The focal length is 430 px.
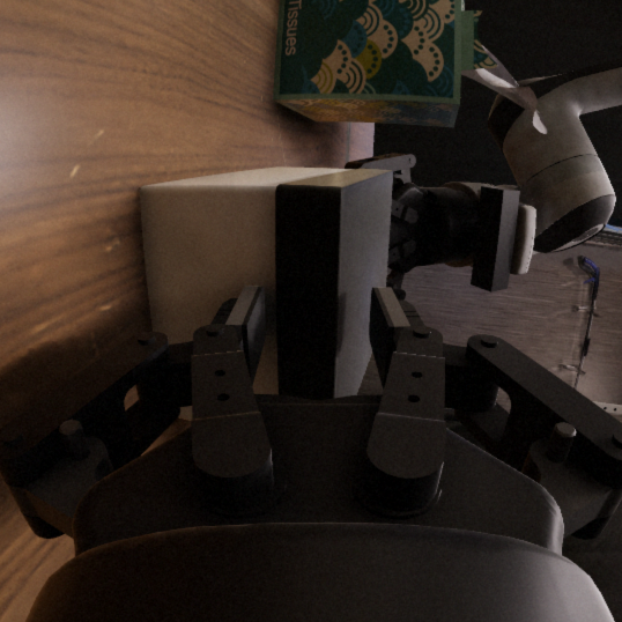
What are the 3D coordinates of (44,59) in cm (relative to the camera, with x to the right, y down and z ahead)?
(-8.4, -7.7, 9.8)

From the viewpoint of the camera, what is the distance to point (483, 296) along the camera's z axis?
6.054 ft

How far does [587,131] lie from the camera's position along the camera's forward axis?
1446mm

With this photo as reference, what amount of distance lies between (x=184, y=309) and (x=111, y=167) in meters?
0.07

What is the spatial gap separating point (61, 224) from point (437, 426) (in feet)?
0.42

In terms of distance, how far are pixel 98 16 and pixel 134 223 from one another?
0.08 meters

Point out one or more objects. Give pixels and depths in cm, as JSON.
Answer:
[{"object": "white tissue", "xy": [496, 80], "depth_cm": 23.8}, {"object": "tissue box", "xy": [367, 21], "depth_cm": 23.4}]

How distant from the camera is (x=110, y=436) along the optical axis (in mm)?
90

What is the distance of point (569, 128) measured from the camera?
33.6 centimetres

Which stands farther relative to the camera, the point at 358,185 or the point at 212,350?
the point at 358,185

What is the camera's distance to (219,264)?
159 mm

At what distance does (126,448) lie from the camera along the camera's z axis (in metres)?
0.10

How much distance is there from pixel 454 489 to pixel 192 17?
0.698 ft

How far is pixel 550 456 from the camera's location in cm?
7.5

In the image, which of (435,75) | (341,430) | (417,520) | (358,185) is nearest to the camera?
(417,520)

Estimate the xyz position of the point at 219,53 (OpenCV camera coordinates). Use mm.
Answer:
(-50, -136, 195)

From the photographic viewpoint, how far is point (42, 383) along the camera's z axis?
12.2 cm

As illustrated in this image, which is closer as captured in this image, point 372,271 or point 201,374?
point 201,374
